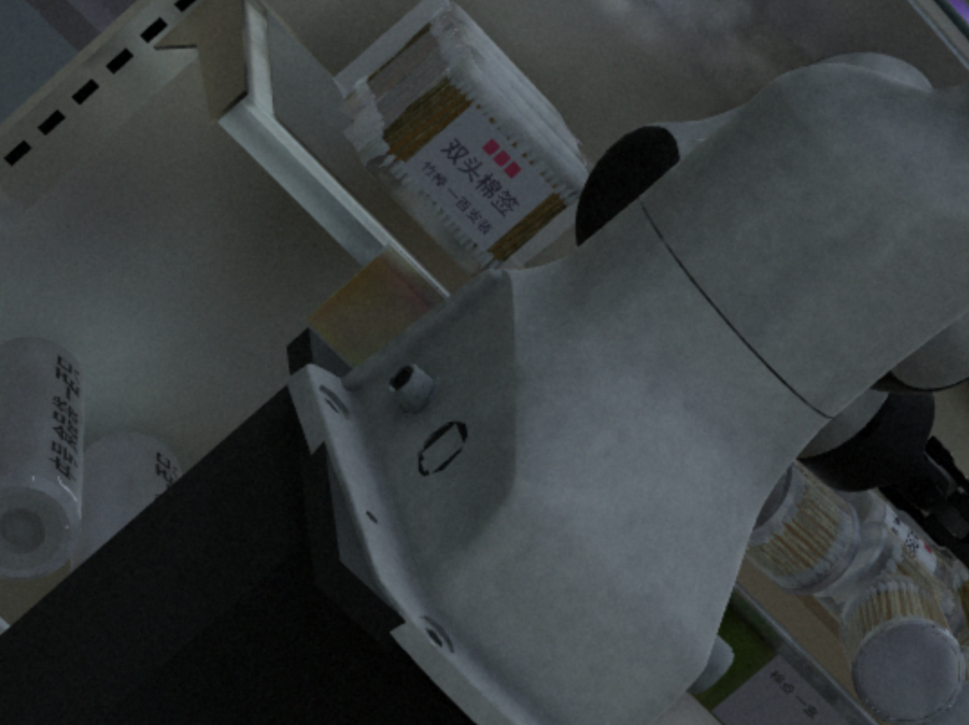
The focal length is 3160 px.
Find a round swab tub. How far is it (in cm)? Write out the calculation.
Pixel: (897, 666)
Edges: (850, 666), (950, 632)
Apparent span = sqrt((950 - 850)^2 + (666 - 632)^2) = 106 px
True span ≈ 5.6 cm
Depth = focal length * true span / apparent span = 3160 * 5.6 / 106 = 166.9 cm
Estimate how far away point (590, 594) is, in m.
1.073
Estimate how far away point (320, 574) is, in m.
1.037
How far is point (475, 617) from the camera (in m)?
1.066
